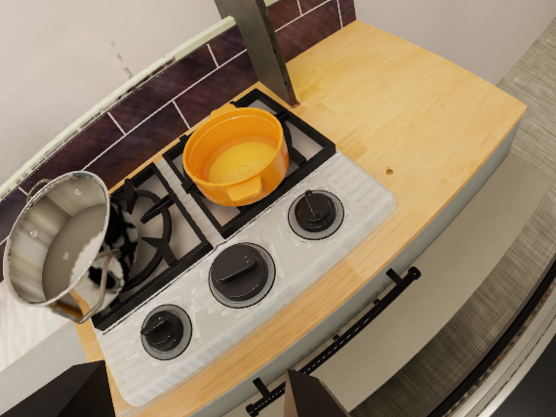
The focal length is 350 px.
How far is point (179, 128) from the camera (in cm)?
44.0
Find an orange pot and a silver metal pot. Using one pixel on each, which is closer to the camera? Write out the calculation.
Orange pot: pixel (240, 152), depth ≈ 34.2 cm
Silver metal pot: pixel (95, 259), depth ≈ 25.9 cm
Compare the depths: 25.9 < 34.2
Closer to the camera: silver metal pot
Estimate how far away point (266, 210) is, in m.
0.32
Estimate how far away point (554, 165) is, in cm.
92.7
